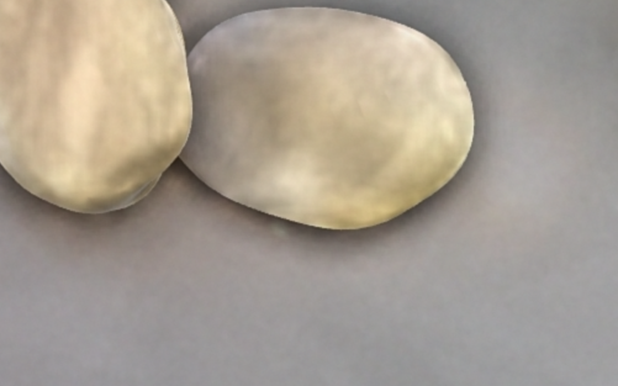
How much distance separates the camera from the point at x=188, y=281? Approximately 338 mm
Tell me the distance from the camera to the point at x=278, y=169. Approximately 330 mm
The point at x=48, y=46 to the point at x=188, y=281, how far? Approximately 37 mm
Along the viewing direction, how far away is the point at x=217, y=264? Approximately 338 mm
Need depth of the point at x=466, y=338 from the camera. Approximately 335 mm
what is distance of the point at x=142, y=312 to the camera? Approximately 337 mm
